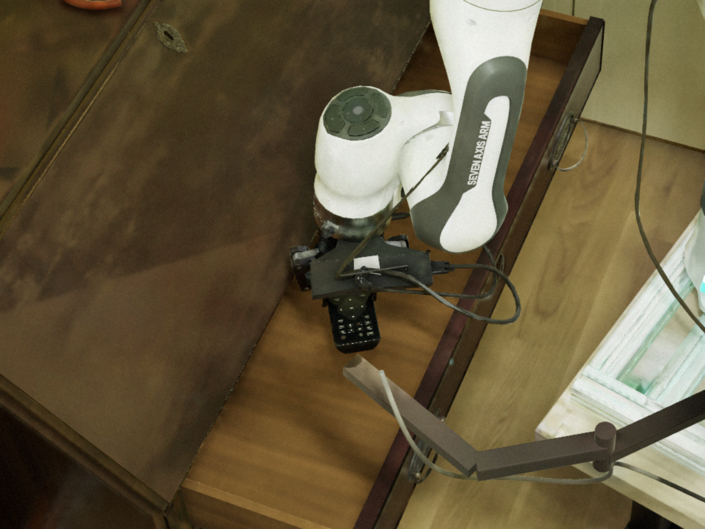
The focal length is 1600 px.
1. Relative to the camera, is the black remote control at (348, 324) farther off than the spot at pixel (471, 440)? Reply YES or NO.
NO.
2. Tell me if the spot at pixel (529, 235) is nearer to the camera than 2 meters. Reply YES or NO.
NO.
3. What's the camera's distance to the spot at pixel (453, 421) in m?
2.8 meters.
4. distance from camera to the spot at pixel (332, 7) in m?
2.1 meters.
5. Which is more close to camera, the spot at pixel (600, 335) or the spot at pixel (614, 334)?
The spot at pixel (614, 334).
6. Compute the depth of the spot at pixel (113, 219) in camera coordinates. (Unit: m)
1.8 meters.
